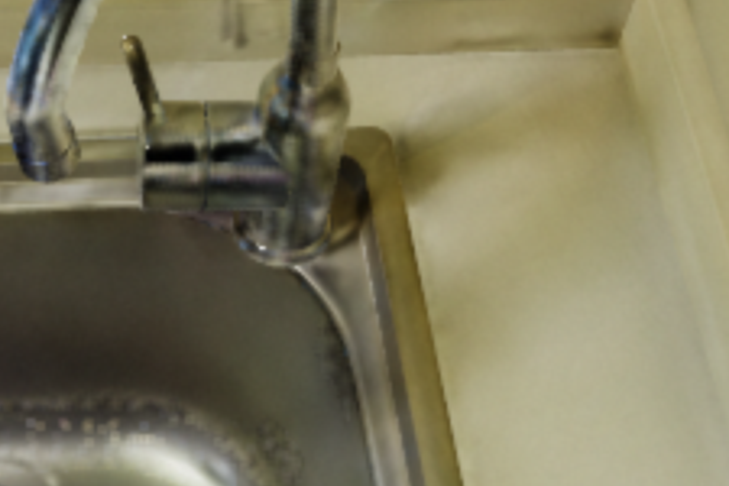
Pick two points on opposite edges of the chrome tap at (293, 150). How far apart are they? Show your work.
Actual size: about 5.9 cm
Edge pixels: (207, 150), (342, 150)
Size in pixels = 342 - 207 = 135 px
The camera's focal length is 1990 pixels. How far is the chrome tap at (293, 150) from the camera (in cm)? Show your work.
Distance from the camera = focal length * actual size / size in pixels = 1990 * 5.9 / 135 = 87.0 cm
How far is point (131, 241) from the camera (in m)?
0.970
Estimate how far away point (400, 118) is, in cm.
97.4
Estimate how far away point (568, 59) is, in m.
0.997
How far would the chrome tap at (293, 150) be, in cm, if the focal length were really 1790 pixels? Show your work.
Distance from the camera = focal length * actual size / size in pixels = 1790 * 5.9 / 135 = 78.2 cm
